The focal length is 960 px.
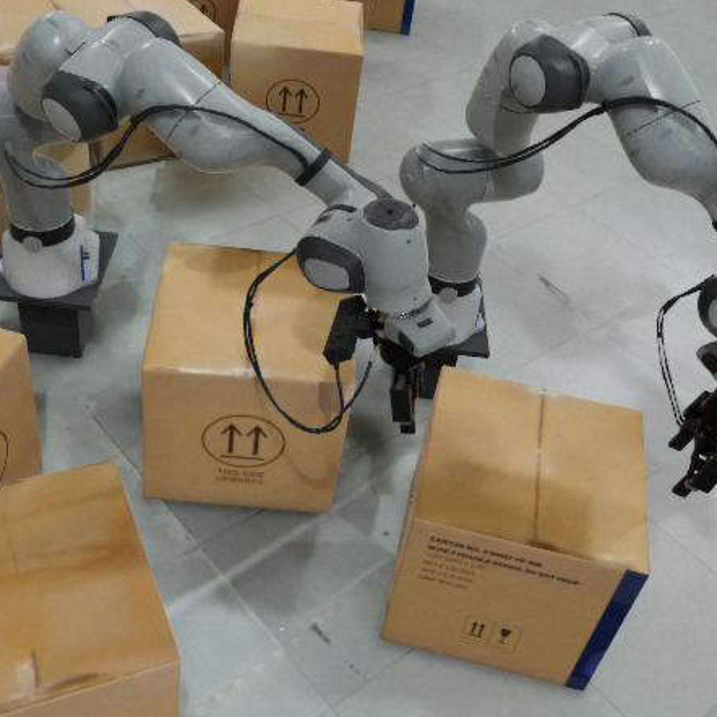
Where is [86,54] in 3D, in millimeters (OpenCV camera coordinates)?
(-359, -402, 1256)

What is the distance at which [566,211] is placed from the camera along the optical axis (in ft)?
8.446

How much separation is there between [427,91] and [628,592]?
203.1 centimetres

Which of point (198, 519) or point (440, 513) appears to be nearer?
point (440, 513)

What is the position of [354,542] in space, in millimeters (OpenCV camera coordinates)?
(-7, 322, 1668)

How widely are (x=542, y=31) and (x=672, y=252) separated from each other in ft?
4.191

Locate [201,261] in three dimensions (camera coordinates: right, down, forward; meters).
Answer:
(-0.275, -0.169, 1.672)

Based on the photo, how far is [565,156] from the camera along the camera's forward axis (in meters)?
2.800

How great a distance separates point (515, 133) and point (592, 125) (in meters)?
1.625

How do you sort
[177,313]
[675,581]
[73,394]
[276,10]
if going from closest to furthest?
[177,313] < [675,581] < [73,394] < [276,10]

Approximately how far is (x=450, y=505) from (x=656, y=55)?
2.133 ft

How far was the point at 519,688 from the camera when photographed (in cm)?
150.3

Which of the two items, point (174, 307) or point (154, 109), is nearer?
point (154, 109)

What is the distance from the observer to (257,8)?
2517 mm

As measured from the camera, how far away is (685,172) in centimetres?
122.3

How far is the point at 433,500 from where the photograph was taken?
134.8 cm

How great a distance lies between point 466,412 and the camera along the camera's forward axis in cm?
148.9

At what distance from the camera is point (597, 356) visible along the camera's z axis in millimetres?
2139

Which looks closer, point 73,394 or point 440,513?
point 440,513

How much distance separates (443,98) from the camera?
9.759 ft

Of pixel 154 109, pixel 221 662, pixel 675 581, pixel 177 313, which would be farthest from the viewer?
pixel 675 581

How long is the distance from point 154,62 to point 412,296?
440mm

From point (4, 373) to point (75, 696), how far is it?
1.828ft
